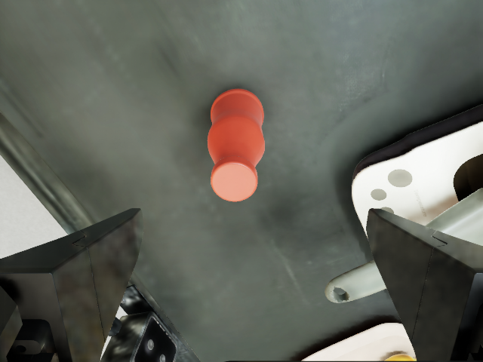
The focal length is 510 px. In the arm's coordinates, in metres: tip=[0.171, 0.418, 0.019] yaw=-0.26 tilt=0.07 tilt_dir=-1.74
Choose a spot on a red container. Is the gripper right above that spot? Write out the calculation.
Red container: pixel (229, 173)
Where the gripper would land: (252, 174)
Error right in the image ≈ -0.010 m
Error up in the image ≈ 0.000 m
Image right, in the arm's axes = (cos(yaw), sin(yaw)) = (cos(-0.26), sin(-0.26)) = (0.966, -0.257)
Image up, in the arm's axes = (-sin(yaw), cos(yaw)) = (0.257, 0.966)
Move = error right × image right + error up × image up = -0.010 × (0.966, -0.257) + 0.000 × (0.257, 0.966) = (-0.010, 0.003) m
Goal = tip + move = (0.171, 0.418) + (-0.010, 0.003) = (0.161, 0.421) m
Length of the move = √((-0.010)² + 0.003²) = 0.010 m
Lined up (within 0.02 m)? 0.010 < 0.02, so yes
